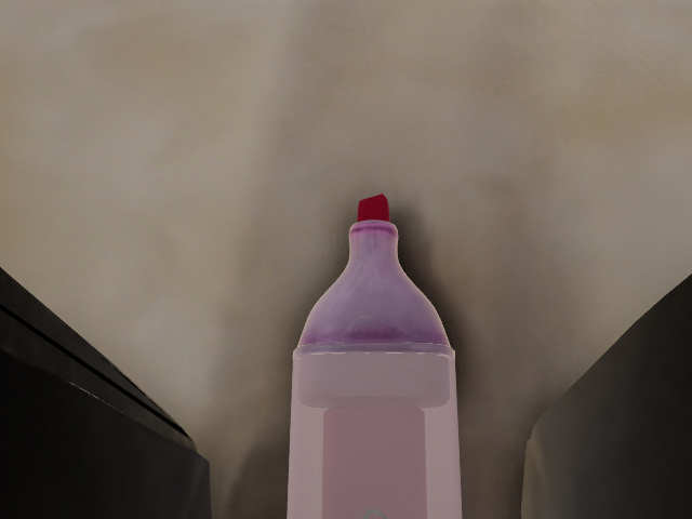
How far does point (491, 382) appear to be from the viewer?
0.110 m

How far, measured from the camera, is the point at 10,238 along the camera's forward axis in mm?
120

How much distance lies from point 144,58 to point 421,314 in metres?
0.072

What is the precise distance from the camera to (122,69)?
0.428 ft

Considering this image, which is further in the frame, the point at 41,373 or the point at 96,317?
the point at 96,317

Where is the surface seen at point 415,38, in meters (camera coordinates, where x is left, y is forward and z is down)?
(-0.013, 0.131, -0.041)

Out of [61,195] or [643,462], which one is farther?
[61,195]

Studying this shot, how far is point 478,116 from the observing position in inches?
4.94

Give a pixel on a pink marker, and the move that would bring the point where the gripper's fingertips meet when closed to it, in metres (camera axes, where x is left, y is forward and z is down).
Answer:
(351, 440), offset (0.002, 0.000, 0.001)

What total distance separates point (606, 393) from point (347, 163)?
73 mm

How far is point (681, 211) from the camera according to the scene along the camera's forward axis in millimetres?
118

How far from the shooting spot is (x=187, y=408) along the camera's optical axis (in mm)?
110

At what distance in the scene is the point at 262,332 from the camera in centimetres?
11.3

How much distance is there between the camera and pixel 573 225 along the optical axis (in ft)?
0.387

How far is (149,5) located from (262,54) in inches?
0.95

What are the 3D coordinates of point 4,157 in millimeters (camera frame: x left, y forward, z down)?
(59, 125, -18)

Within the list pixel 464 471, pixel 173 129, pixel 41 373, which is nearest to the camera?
pixel 41 373
